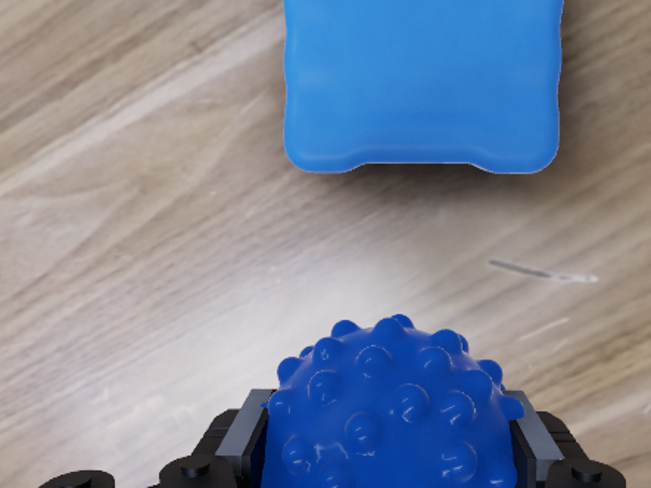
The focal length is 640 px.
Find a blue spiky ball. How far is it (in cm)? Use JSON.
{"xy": [396, 420], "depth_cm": 11.8}
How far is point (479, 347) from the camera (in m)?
0.23
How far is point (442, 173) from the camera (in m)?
0.23
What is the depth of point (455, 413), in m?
0.12
